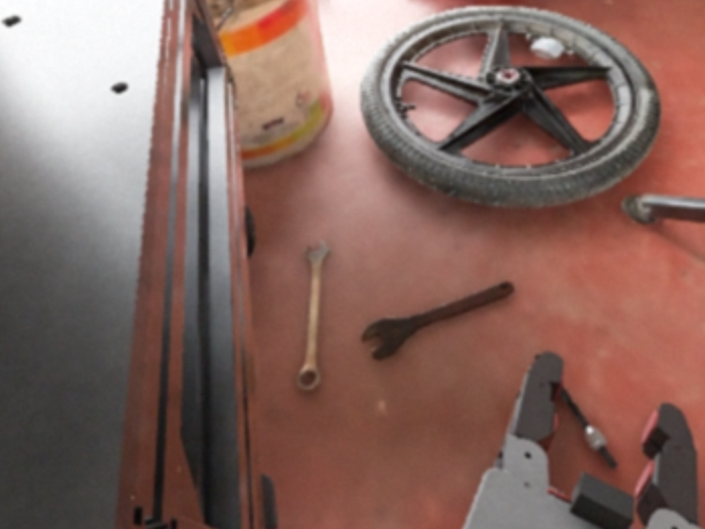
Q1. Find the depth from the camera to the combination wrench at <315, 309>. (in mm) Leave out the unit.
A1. 652

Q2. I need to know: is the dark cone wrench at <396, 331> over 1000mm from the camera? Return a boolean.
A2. false

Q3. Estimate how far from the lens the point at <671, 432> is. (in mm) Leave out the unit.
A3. 468

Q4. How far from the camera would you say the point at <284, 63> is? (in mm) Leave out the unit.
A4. 683

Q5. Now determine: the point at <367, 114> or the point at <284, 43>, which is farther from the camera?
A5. point at <367, 114>

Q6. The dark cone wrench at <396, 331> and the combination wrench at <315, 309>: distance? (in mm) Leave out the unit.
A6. 108

